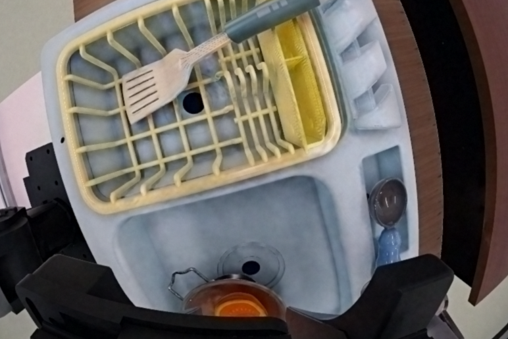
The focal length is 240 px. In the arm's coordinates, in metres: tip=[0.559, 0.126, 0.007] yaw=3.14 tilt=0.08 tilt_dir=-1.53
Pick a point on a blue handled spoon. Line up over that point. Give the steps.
Blue handled spoon: at (387, 210)
Going straight down, the gripper lands at: (244, 246)
Error right in the image: about 0.113 m
Error up in the image: about 0.054 m
Image right, in the arm's axes = (cos(yaw), sin(yaw)) = (cos(3.14), sin(3.14)) = (-1.000, 0.002)
Image up, in the arm's axes = (-sin(yaw), cos(yaw)) = (-0.002, -1.000)
Move = error right * image right + error up * image up = 0.113 * (-1.000, 0.002) + 0.054 * (-0.002, -1.000) = (-0.113, -0.054) m
Goal = tip + move = (0.559, 0.126) + (-0.113, -0.054) = (0.446, 0.072) m
Distance to move = sqrt((-0.113)^2 + (-0.054)^2) = 0.125 m
Lined up before moving (within 0.02 m)? 0.125 >= 0.02, so no
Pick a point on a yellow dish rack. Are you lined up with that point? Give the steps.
Yellow dish rack: at (310, 120)
Going straight down, the gripper lands at: (244, 246)
Error right in the image: about 0.045 m
Error up in the image: about 0.121 m
Image right, in the arm's axes = (cos(yaw), sin(yaw)) = (cos(3.14), sin(3.14)) = (-1.000, 0.002)
Image up, in the arm's axes = (-sin(yaw), cos(yaw)) = (-0.002, -1.000)
Move = error right * image right + error up * image up = 0.045 * (-1.000, 0.002) + 0.121 * (-0.002, -1.000) = (-0.045, -0.121) m
Goal = tip + move = (0.559, 0.126) + (-0.045, -0.121) = (0.514, 0.005) m
Distance to move = sqrt((-0.045)^2 + (-0.121)^2) = 0.129 m
Lined up (within 0.02 m)? 0.129 >= 0.02, so no
